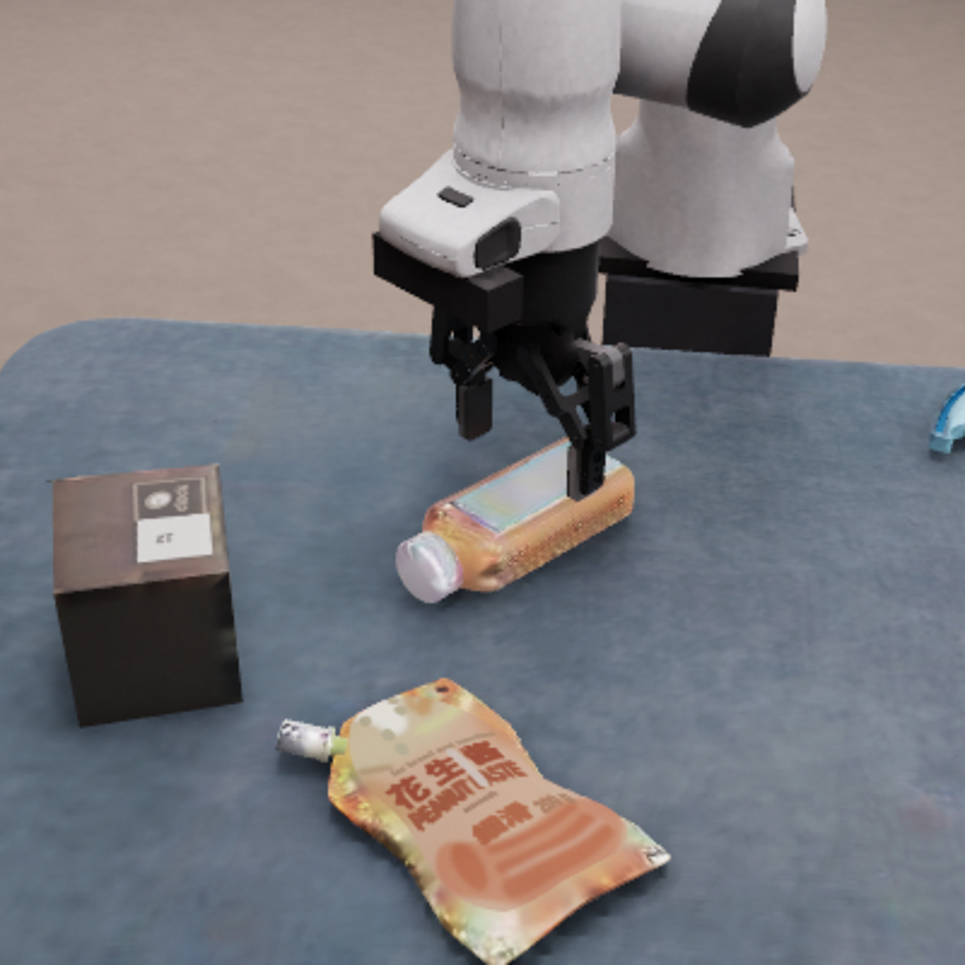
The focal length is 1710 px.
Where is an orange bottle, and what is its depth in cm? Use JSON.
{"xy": [500, 529], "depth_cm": 100.8}
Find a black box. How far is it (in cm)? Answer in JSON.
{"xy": [162, 599], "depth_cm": 86.8}
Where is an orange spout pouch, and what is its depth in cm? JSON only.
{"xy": [442, 778], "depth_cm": 86.3}
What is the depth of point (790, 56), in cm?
91.1
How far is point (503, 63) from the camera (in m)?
0.862
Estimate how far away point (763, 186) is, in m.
1.372
